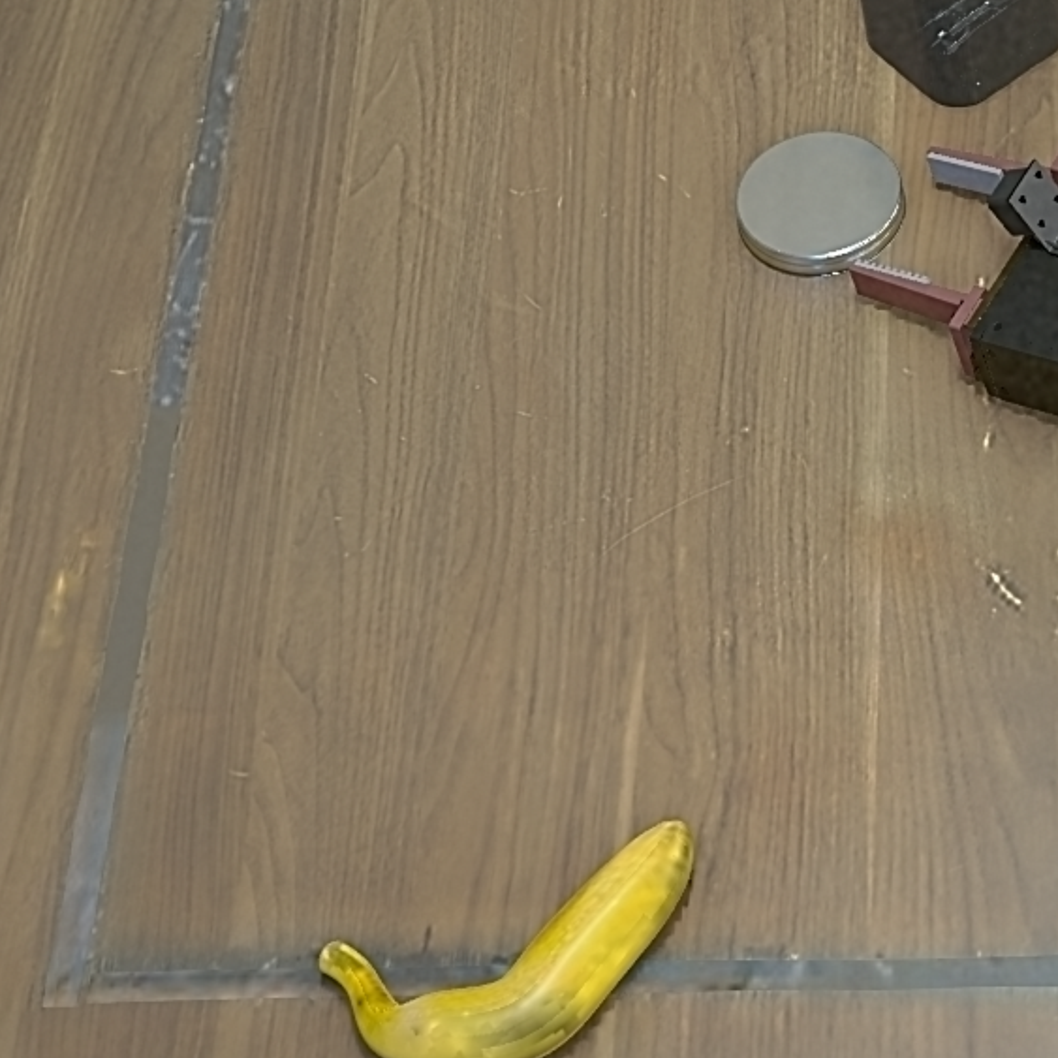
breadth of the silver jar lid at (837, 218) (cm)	8
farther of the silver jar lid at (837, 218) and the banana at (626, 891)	silver jar lid
